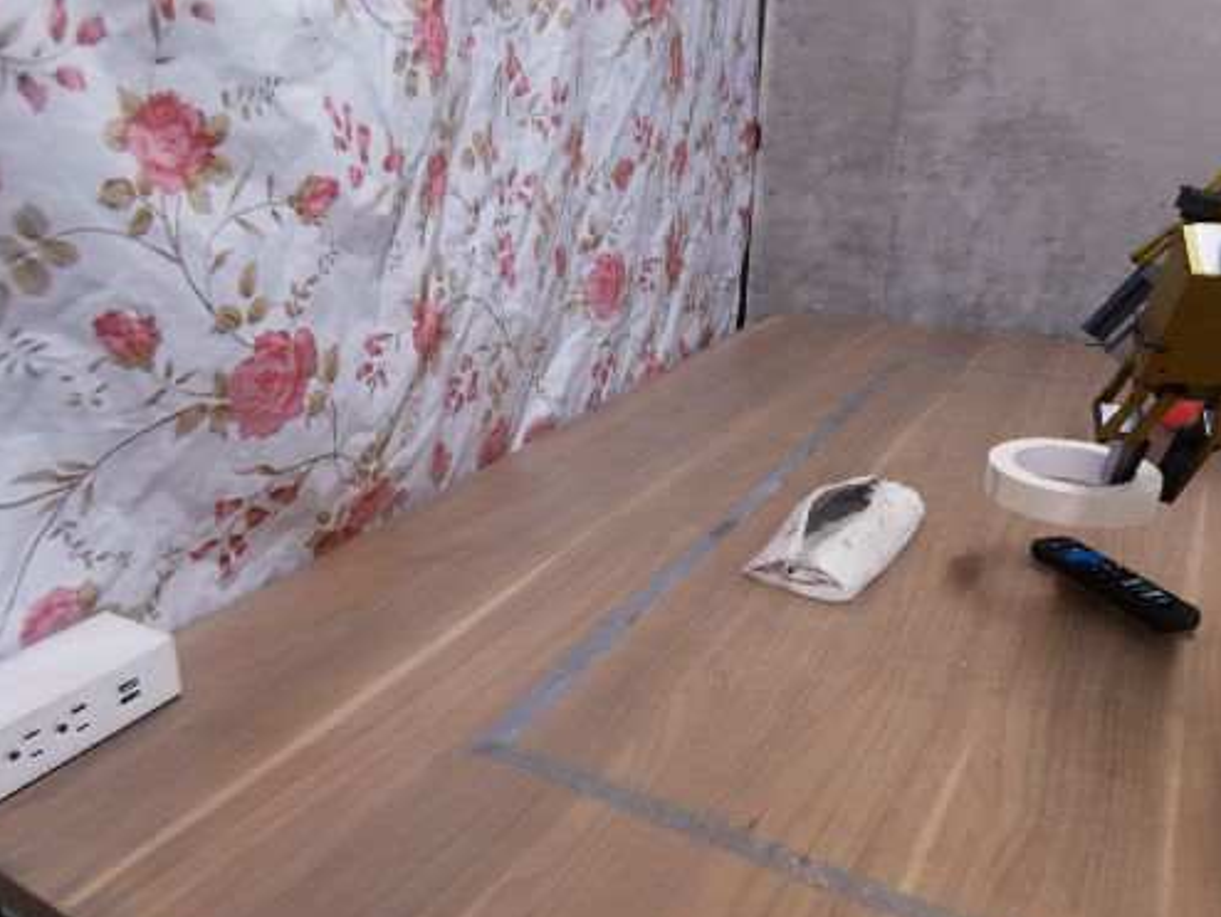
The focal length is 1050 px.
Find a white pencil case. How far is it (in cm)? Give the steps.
Pixel: (844, 557)
Endpoints: (796, 505), (879, 576)
Span in the image = sqrt((879 - 796)**2 + (576 - 505)**2) = 109 px
Physical span ~ 8.6 cm
Depth = focal length * physical span / span in the image = 1050 * 8.6 / 109 = 82.8 cm
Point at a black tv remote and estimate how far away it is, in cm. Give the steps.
Pixel: (1123, 582)
Endpoints: (1035, 538), (1192, 630)
Span in the image = sqrt((1192 - 1035)**2 + (630 - 538)**2) = 182 px
Physical span ~ 13.9 cm
Depth = focal length * physical span / span in the image = 1050 * 13.9 / 182 = 80.2 cm
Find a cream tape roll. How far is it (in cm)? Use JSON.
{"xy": [1096, 502], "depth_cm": 71.4}
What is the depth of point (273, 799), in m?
0.590
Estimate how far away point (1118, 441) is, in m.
0.729
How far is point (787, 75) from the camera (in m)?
1.670
